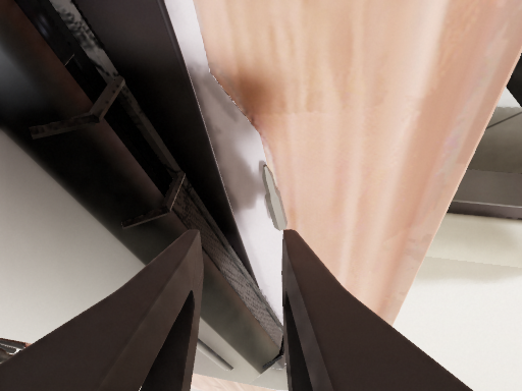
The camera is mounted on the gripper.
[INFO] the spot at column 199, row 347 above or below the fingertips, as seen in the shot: Below
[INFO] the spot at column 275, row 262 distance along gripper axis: 3.5 centimeters
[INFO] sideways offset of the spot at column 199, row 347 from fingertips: Left 2.1 centimeters
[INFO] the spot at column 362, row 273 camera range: 14.1 centimeters
